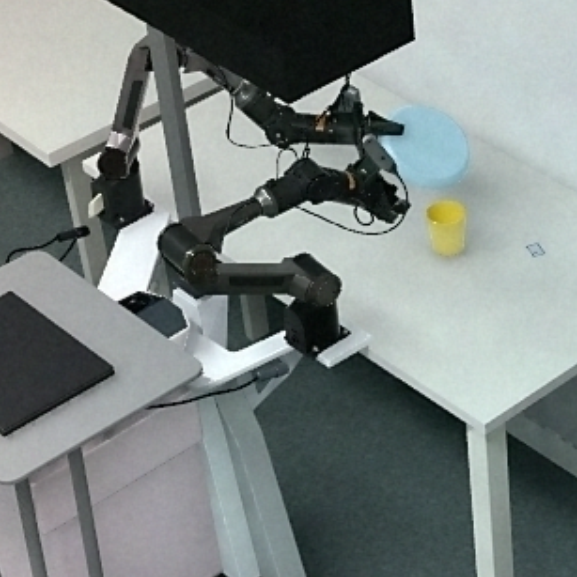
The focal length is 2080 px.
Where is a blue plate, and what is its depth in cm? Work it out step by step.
Pixel: (438, 155)
Edges: (403, 107), (451, 185)
Apparent size = √((451 - 403)² + (185 - 107)²) = 92 px
Real size ≈ 17.7 cm
Distance = focal length × real size / apparent size = 2080 × 17.7 / 92 = 400.2 cm
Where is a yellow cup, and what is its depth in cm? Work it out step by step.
Pixel: (452, 239)
Edges: (446, 201), (446, 255)
Apparent size = 255 - 201 = 54 px
Real size ≈ 10.3 cm
Distance = focal length × real size / apparent size = 2080 × 10.3 / 54 = 396.7 cm
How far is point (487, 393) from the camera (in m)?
3.612
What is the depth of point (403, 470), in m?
4.592
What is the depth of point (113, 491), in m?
3.740
